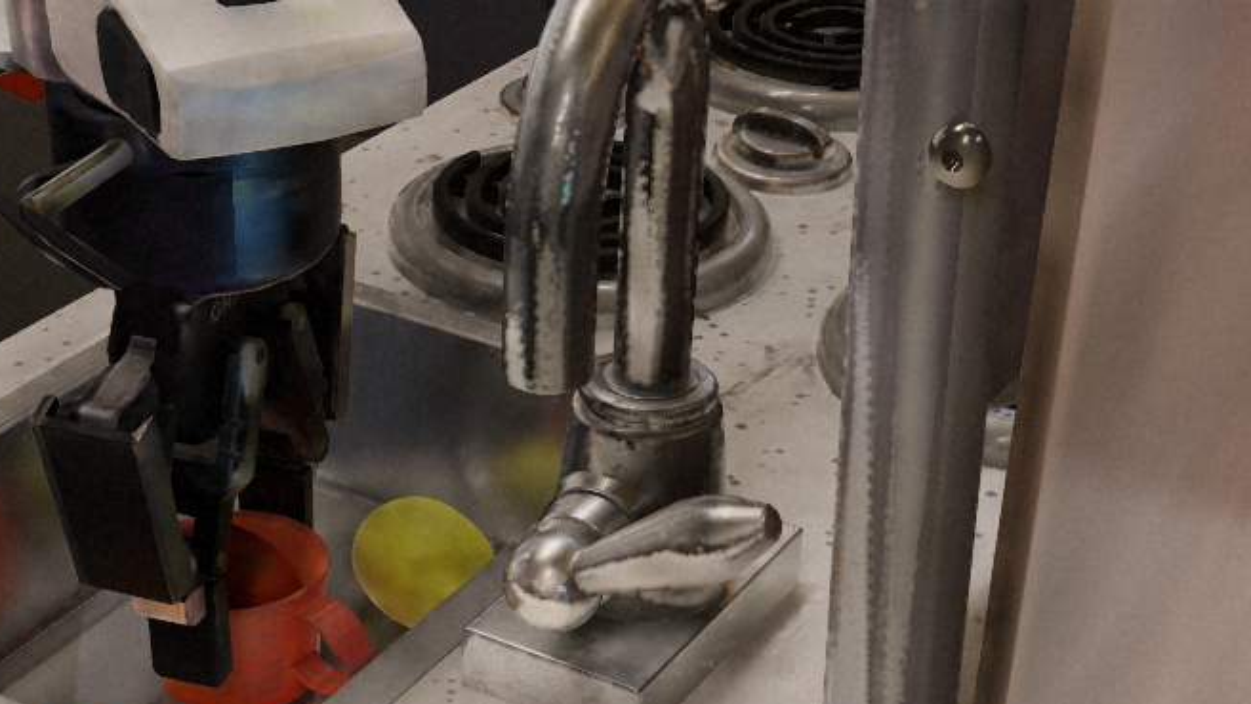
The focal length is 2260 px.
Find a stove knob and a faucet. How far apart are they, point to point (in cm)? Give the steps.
Stove knob: pixel (767, 130), depth ≈ 84.6 cm
Faucet: pixel (569, 71), depth ≈ 43.3 cm
Gap across the image ≈ 10.1 cm
Depth gap = 84.6 − 43.3 = 41.3 cm
Distance = √(gap across the image² + depth gap²) = √(10.1² + 41.3²) = 42.5 cm
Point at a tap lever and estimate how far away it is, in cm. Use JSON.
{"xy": [599, 544], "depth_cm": 52.3}
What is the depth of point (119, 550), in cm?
59.2
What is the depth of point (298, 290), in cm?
66.7
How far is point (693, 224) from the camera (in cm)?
52.4
